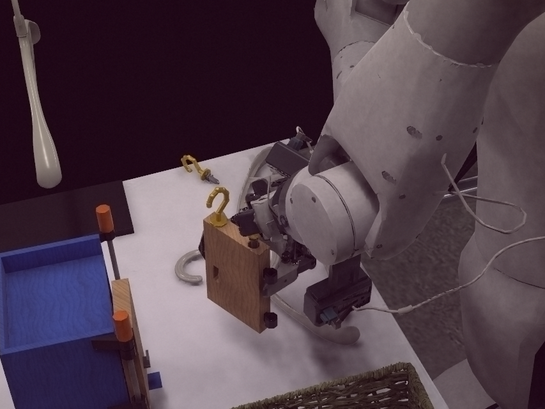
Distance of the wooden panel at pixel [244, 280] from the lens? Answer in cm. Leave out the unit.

137

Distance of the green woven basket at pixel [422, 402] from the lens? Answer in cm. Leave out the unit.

122

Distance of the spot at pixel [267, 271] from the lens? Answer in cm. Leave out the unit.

134

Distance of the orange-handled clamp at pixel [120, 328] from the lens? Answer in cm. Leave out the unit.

123

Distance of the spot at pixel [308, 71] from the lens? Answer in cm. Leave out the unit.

284

